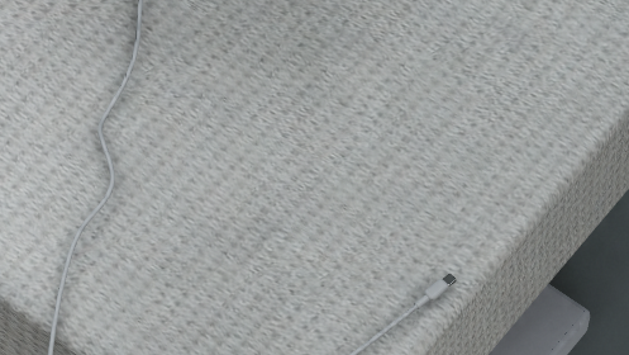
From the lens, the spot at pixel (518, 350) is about 3.41 m away.
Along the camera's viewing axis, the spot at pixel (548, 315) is 3.42 m out.
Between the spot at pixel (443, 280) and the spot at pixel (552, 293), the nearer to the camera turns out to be the spot at pixel (443, 280).
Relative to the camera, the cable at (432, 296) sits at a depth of 2.63 m.
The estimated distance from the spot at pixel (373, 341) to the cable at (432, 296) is 0.05 m.
